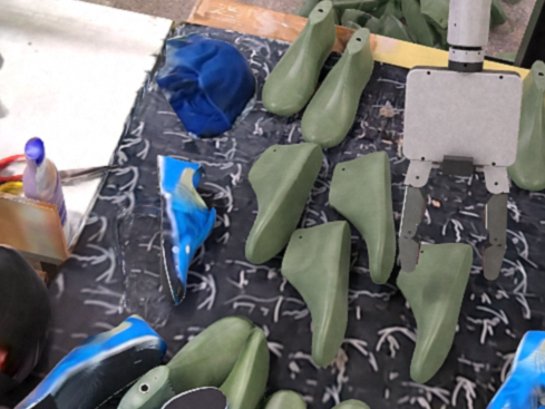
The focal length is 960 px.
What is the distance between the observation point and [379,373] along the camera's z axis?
55.61 inches

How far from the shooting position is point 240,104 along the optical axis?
65.91 inches

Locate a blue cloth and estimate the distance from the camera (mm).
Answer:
(212,78), 1659 mm

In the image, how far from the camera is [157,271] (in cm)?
149.8

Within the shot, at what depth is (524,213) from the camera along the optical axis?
1587 millimetres

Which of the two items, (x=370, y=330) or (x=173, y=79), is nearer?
(x=370, y=330)

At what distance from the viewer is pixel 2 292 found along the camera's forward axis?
1.321 m

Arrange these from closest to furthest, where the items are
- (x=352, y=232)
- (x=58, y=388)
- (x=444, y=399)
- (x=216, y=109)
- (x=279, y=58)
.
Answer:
(x=58, y=388)
(x=444, y=399)
(x=352, y=232)
(x=216, y=109)
(x=279, y=58)

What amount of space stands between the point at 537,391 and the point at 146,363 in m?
0.546

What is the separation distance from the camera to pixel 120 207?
1563 millimetres

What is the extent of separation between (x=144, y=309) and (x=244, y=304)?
15.1cm

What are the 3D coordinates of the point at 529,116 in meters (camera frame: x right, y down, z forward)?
(0.442, -0.151, 1.624)

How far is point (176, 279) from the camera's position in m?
1.417

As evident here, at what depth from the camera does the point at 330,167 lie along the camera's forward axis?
5.334ft

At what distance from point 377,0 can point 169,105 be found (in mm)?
1343

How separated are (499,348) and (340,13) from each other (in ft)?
5.407

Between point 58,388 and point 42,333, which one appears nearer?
point 58,388

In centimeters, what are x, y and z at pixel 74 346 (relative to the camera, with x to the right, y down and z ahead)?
(-29.0, 20.7, 142.2)
